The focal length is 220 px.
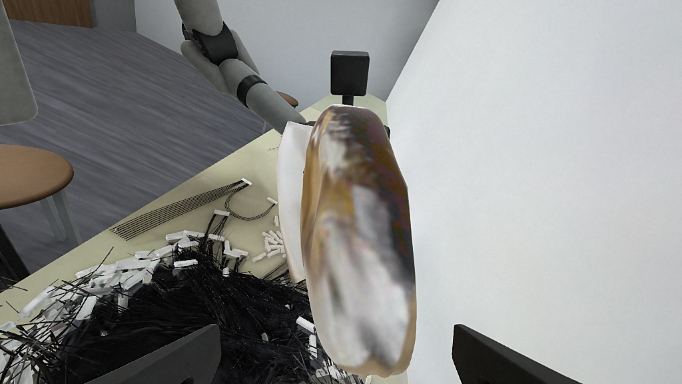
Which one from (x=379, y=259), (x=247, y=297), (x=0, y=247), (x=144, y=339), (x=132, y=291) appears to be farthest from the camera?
(x=0, y=247)

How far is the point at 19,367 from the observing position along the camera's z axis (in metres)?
0.175

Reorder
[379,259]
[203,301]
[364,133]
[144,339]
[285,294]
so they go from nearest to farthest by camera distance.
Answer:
1. [379,259]
2. [364,133]
3. [144,339]
4. [203,301]
5. [285,294]

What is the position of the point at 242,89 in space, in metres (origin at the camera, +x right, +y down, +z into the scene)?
(-0.187, -0.196, 0.417)

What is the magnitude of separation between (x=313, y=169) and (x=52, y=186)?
102.2 centimetres

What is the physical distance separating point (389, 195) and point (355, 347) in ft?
0.193

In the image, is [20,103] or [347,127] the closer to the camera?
[347,127]

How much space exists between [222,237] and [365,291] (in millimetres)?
457

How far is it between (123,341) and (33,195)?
81.3 cm

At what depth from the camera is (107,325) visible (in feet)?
0.692

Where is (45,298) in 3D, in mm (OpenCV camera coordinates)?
(-284, 102, 211)

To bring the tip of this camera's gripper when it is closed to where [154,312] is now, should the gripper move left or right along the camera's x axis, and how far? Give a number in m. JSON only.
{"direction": "left", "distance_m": 0.202}

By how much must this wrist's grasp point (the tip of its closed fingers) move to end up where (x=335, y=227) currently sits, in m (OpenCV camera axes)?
(-0.001, -0.039, 0.011)

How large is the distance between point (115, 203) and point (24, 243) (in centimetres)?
33.2

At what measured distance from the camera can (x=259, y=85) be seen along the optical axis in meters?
0.418

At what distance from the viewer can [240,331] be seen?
0.973 feet

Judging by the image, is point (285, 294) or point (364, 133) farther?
point (285, 294)

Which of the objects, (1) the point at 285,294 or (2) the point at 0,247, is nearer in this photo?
(1) the point at 285,294

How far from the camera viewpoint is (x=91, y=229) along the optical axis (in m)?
1.038

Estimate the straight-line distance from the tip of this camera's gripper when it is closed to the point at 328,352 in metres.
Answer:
0.014

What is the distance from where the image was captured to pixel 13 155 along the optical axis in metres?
0.694

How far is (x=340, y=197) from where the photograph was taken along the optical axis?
3.86 inches

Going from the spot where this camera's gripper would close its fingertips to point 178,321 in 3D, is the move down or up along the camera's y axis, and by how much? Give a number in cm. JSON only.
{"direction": "down", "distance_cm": 8.6}

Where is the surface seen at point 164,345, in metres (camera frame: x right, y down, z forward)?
(-0.175, 0.151, 0.217)

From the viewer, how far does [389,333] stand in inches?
3.04

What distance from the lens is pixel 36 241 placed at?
0.922m

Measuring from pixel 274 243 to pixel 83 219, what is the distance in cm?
122.6
